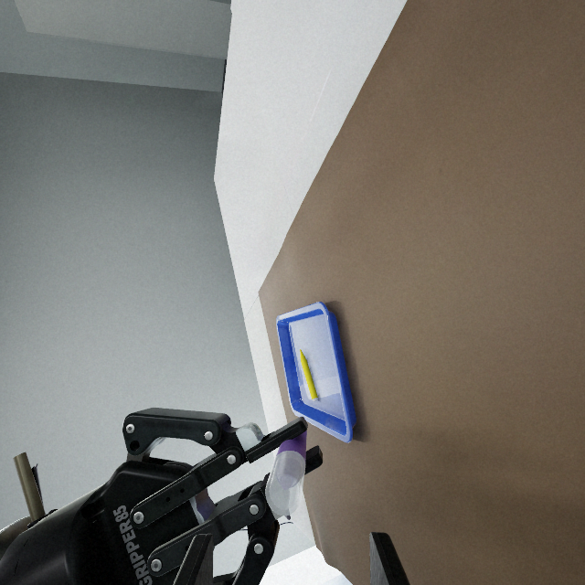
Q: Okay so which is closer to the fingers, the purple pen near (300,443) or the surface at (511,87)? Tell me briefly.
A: The purple pen near (300,443) is nearest.
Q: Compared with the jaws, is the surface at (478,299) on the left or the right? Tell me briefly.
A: I'm going with right.
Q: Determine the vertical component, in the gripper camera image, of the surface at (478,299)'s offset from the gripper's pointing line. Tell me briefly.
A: I'd say 101 mm up.
